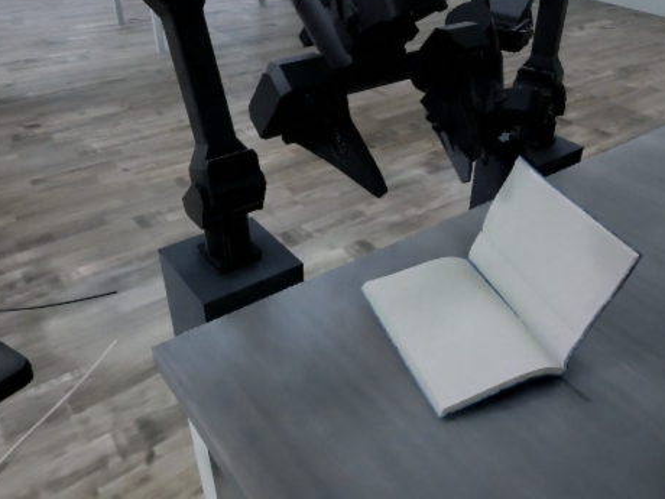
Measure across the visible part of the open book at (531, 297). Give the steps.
Real span: about 25.1 cm
Endpoints: (420, 389), (613, 231)
Span in the image = sqrt((613 - 420)^2 + (389 - 231)^2) = 249 px
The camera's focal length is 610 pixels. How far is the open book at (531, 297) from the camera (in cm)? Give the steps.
Distance from the camera = focal length * real span / span in the image = 610 * 25.1 / 249 = 61.5 cm
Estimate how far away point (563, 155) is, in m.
1.10
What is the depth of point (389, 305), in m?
0.71
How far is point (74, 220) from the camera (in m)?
2.22
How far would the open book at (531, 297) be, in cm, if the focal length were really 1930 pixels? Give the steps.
Distance from the camera = focal length * real span / span in the image = 1930 * 25.1 / 249 = 194.6 cm
